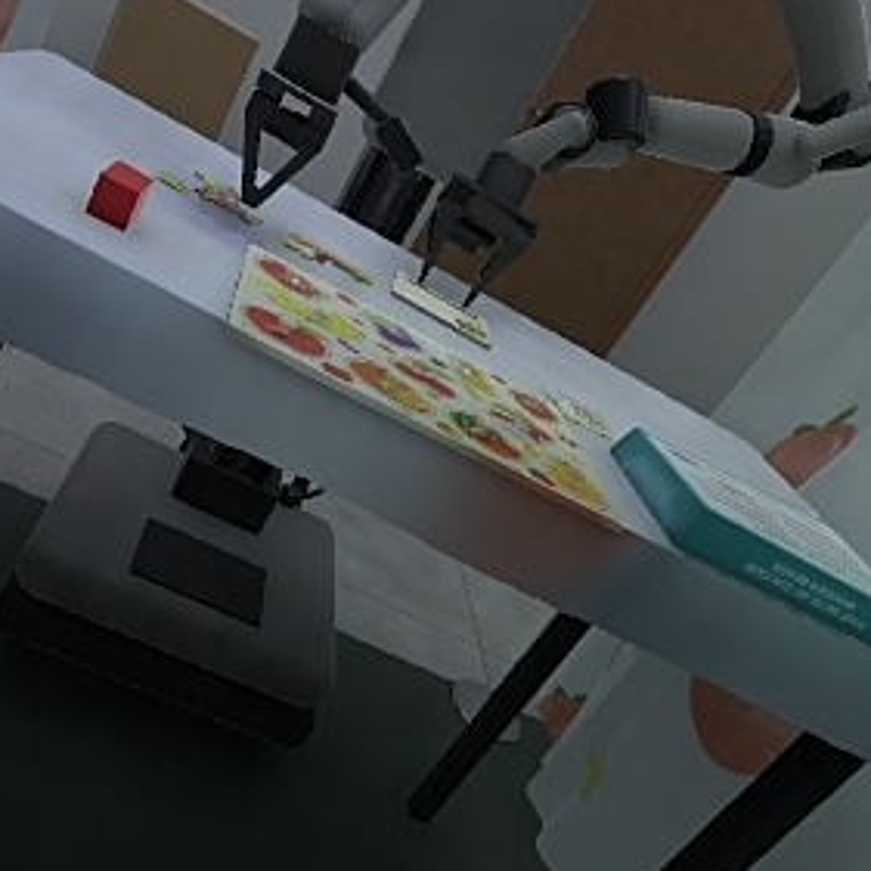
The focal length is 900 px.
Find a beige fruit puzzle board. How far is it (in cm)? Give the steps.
Pixel: (255, 283)
Opposite edges: (236, 286), (601, 481)
Size in pixels = sqrt((601 - 236)^2 + (481 - 286)^2) = 414 px
Actual size ≈ 28.4 cm
Depth = focal length * actual size / size in pixels = 900 * 28.4 / 414 = 61.7 cm
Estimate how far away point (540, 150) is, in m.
0.884
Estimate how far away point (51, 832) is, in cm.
108.0
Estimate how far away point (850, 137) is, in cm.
94.5
